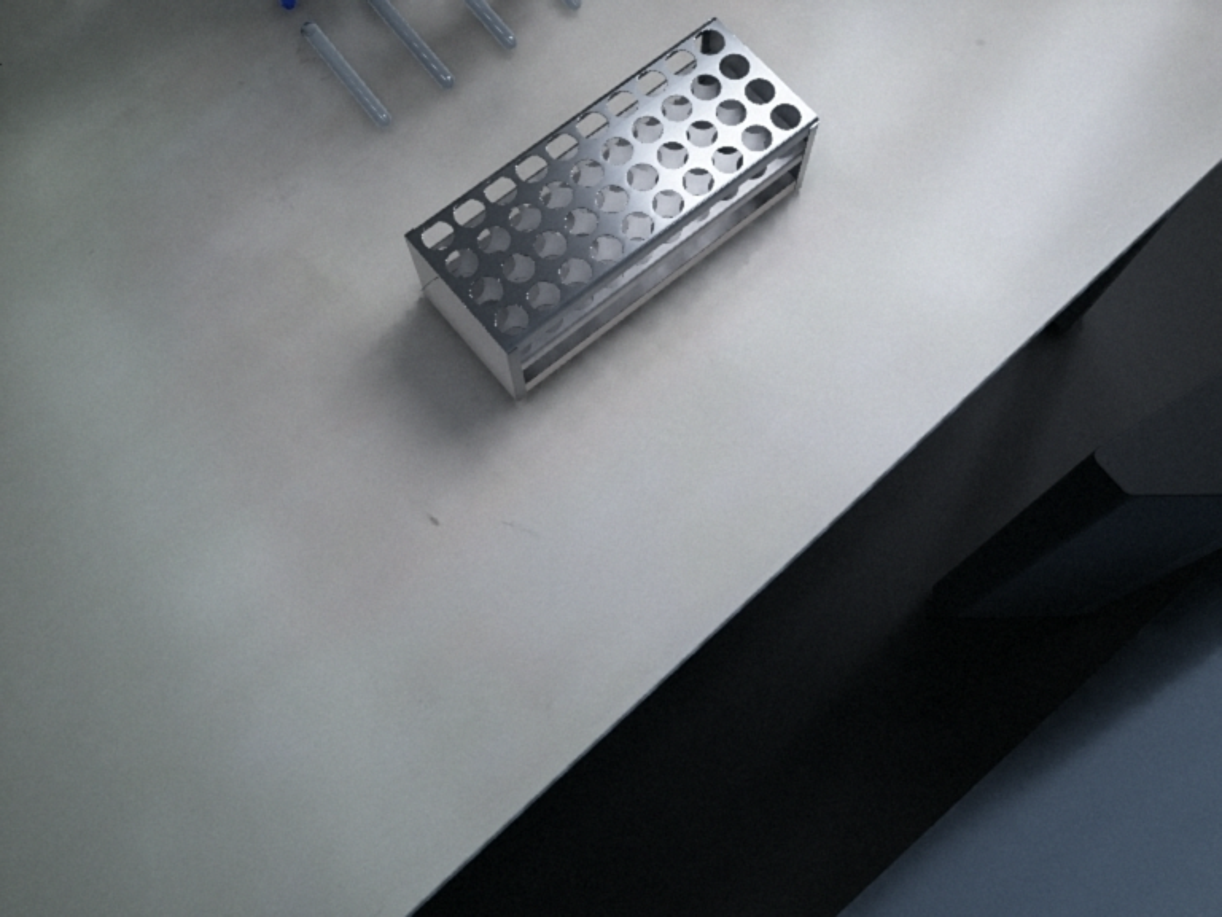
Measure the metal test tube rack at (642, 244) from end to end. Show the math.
Real span ≈ 28.7 cm
Endpoints: (452, 325), (777, 77)
Span in pixels = √((777 - 452)² + (325 - 77)²) = 409 px
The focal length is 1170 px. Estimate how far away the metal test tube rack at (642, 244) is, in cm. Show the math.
Distance = focal length × real span / span in pixels = 1170 × 28.7 / 409 = 82.1 cm
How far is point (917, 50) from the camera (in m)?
0.91
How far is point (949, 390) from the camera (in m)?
0.82
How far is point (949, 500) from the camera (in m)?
1.56
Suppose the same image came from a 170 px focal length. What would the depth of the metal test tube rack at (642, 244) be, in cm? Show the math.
Distance = focal length × real span / span in pixels = 170 × 28.7 / 409 = 11.9 cm
